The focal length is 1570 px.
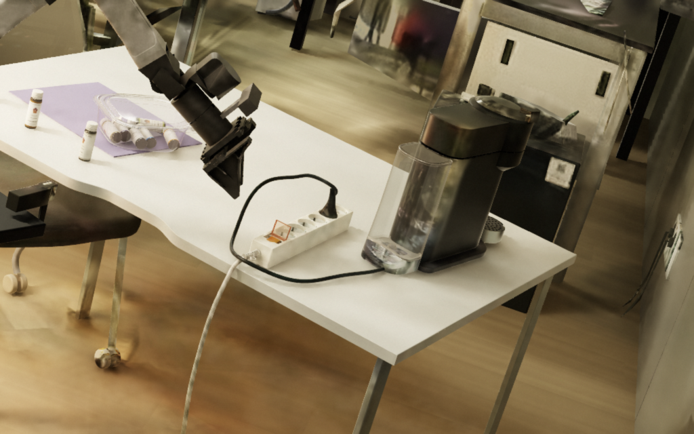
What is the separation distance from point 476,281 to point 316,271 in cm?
35.1

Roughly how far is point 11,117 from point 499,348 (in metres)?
1.917

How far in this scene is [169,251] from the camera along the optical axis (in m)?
4.570

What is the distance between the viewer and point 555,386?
4474 millimetres

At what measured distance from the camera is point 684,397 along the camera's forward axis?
3.725m

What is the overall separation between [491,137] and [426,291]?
0.324 m

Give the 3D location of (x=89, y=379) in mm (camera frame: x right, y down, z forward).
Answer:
(-621, 391, 3791)

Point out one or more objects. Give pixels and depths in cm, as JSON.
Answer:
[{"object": "white power strip", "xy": [280, 239], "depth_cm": 287.7}, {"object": "black power cable", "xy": [324, 279], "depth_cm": 284.6}, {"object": "bottle", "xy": [31, 112], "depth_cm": 311.3}, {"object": "clear water tank", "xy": [406, 218], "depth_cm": 293.3}, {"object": "clear plastic container", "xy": [160, 119], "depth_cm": 319.1}, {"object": "black coffee machine", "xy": [481, 161], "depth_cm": 302.5}]

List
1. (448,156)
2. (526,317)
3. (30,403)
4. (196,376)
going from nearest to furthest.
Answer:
(448,156) → (526,317) → (30,403) → (196,376)

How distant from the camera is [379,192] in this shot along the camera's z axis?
335.0 centimetres

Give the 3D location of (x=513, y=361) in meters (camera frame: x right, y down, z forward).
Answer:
(0.360, 0.313, 3.407)

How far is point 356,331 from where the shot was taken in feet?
8.895

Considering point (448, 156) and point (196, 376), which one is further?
point (196, 376)

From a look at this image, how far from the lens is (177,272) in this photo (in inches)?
175.69

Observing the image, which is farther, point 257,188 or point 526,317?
point 526,317

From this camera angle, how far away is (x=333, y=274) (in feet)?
9.517

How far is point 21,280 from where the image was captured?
4063mm

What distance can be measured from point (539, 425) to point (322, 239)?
4.716ft
